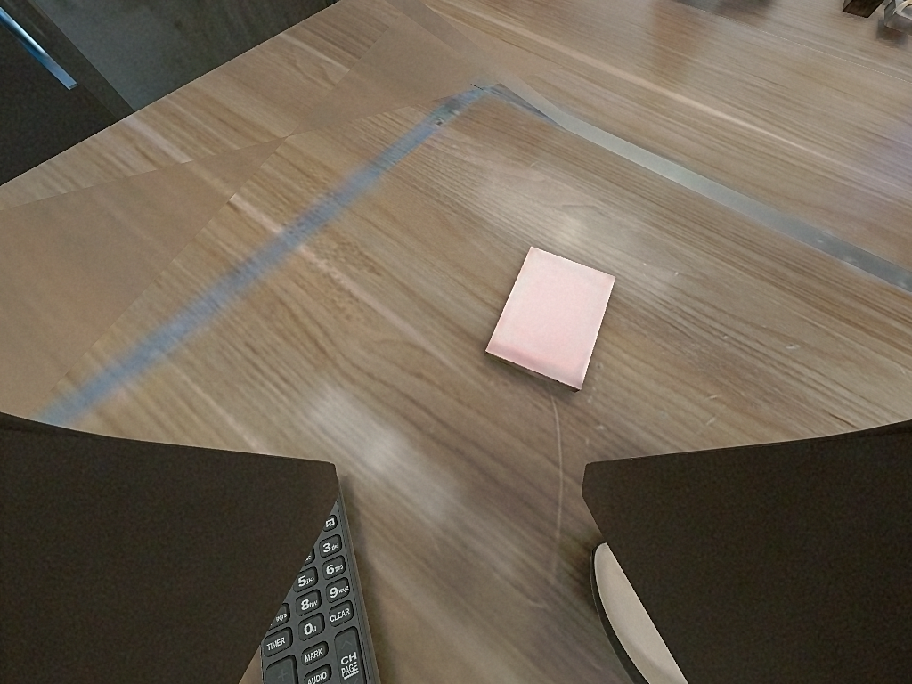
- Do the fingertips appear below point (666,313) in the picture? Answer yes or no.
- Yes.
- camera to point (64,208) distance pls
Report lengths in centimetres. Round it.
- Somewhere near 23 cm.
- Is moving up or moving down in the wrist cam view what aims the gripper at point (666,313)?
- In the picture, up.
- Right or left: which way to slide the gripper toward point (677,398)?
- Going by the photo, right.
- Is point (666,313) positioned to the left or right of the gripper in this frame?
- Right!
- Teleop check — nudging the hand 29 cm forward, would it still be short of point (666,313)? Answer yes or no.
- no
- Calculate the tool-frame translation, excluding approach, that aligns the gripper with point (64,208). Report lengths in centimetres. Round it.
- Roughly 30 cm to the left and 10 cm up.
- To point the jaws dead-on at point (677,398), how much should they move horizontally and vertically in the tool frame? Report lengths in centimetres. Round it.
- The in-plane displacement from the gripper axis to point (677,398) amounts to 13 cm to the right and 2 cm down.
